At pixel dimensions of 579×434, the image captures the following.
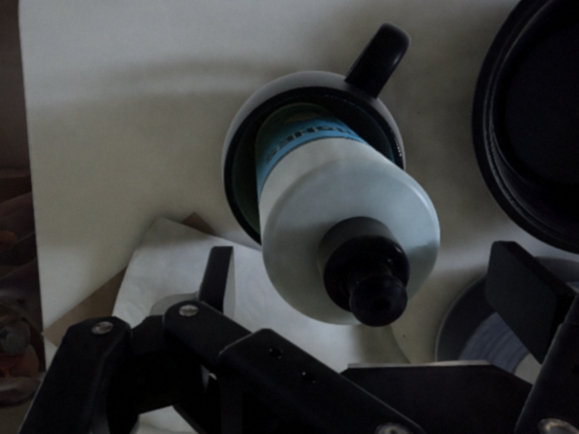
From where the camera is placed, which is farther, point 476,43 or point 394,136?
point 476,43

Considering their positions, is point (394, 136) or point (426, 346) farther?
point (426, 346)

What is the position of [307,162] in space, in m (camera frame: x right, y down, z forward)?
(0.006, -0.019, 0.168)

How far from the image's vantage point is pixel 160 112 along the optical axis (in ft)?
1.123

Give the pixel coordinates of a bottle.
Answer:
(316, 174)

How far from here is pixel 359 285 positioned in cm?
13.1

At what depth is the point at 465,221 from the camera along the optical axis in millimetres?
356

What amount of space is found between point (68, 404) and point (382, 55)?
0.210 meters

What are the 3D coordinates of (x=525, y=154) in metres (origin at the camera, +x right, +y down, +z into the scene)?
(0.162, -0.043, 0.336)

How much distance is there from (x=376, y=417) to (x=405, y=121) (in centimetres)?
28.7

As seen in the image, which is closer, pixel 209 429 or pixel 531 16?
pixel 209 429

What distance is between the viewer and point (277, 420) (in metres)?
0.103

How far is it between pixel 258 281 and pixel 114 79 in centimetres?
17.6

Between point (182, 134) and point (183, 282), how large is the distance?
0.351 feet

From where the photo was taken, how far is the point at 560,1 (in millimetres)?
291

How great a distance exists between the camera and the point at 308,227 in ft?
0.519

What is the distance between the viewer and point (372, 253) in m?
0.142

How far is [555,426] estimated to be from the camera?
0.075m
